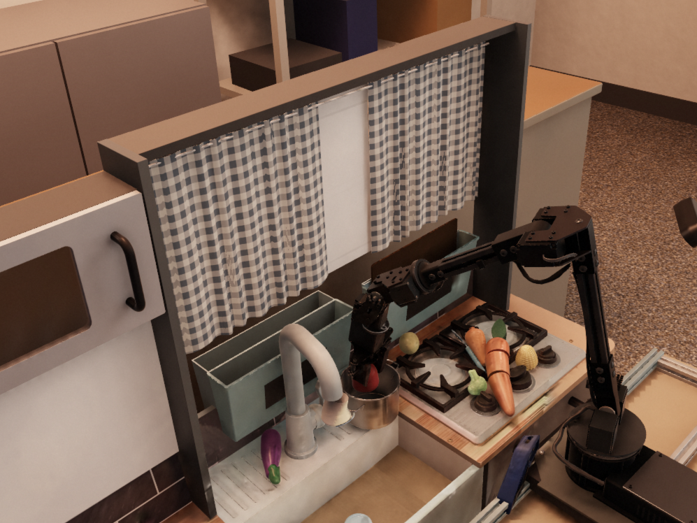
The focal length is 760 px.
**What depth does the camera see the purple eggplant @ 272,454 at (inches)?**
The purple eggplant @ 272,454 sits about 43.1in away.

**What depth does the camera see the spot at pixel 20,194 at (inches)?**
The spot at pixel 20,194 sits about 72.5in away.

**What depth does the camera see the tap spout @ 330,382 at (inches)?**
The tap spout @ 330,382 sits about 37.1in away.

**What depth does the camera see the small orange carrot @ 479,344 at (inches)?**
The small orange carrot @ 479,344 sits about 49.3in away.

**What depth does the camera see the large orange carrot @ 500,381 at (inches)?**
The large orange carrot @ 500,381 sits about 46.4in away.

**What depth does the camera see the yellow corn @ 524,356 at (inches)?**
The yellow corn @ 524,356 sits about 48.8in away.

